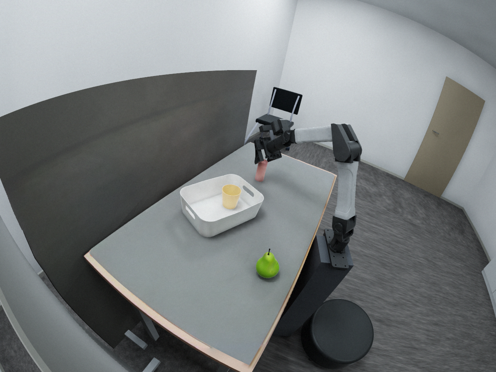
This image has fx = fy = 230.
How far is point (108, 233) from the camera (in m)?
0.702
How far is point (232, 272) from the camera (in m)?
0.665
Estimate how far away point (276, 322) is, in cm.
54.5
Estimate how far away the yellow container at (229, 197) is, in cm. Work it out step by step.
Real size ≈ 10.0 cm
Opposite edges: (231, 184), (231, 209)
Apparent size = 209 − 184 = 25 px
Distance = focal length × real size / apparent size = 230 × 10.0 / 25 = 92.0 cm
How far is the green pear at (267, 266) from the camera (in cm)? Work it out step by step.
Real size ≈ 7.0 cm
Opposite edges: (259, 275), (275, 258)
Apparent size = √((275 − 259)² + (275 − 258)²) = 23 px
Distance = focal length × real size / apparent size = 230 × 7.0 / 23 = 70.0 cm
